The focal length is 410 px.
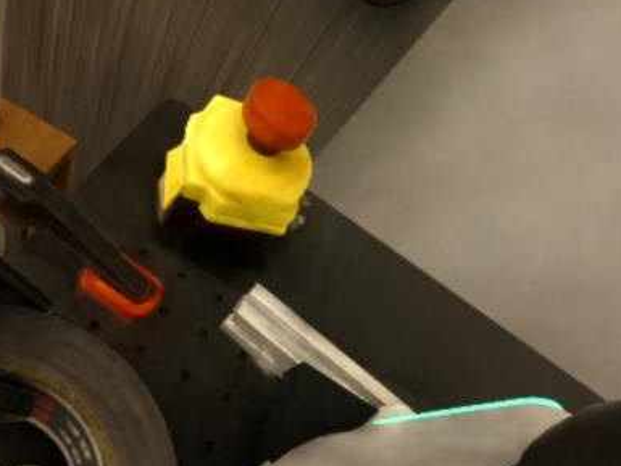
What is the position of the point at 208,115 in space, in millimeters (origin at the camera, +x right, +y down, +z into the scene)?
(-62, -67, 236)

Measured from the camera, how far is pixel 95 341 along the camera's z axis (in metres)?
0.12

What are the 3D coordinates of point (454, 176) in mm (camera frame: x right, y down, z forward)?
(230, -89, 751)

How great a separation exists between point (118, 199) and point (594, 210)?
75.4 centimetres

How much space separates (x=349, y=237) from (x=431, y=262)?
57.0cm

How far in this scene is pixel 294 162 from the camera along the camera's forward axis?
24.1 cm

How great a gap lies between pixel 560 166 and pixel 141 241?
2.237ft

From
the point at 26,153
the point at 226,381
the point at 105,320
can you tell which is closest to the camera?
the point at 105,320

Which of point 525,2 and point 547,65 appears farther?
point 547,65

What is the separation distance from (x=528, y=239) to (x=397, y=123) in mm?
324

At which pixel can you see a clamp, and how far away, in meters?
[13, 200], 0.163 meters

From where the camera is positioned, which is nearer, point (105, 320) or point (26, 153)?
point (105, 320)

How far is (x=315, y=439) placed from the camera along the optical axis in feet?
0.56

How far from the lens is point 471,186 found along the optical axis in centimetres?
75.7

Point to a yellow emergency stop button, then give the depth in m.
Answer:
(234, 199), 0.218 m

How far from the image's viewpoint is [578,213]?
75.3 cm

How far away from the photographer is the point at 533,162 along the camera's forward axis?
0.71 meters

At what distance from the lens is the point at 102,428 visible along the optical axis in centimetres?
10.8

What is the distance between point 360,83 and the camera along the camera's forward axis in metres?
0.50
